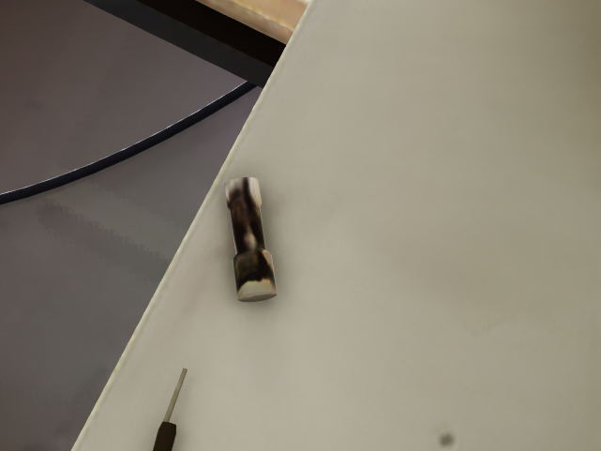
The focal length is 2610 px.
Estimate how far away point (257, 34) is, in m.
0.969
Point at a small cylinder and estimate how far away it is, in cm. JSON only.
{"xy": [248, 242], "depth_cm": 77.6}
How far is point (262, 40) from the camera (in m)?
0.968
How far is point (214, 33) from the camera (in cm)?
96.9
